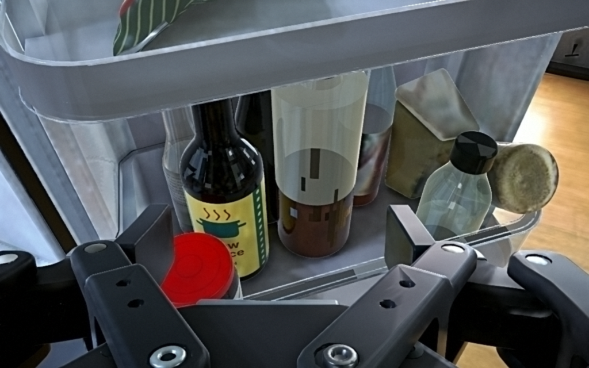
Measure the straight-line distance from the surface at (x=475, y=80) to the surface at (x=523, y=83). (Unit: cm) Answer in a sentence. Answer: It's about 6.0 centimetres.
Tell me how far into the scene the surface at (x=397, y=97) sits, measured from the camera. (Unit: cm) Tell me briefly. Answer: Estimated at 40.2 centimetres.
Estimate depth: the surface at (x=475, y=80). (Unit: cm) Tell me briefly. Answer: 44.2 centimetres.
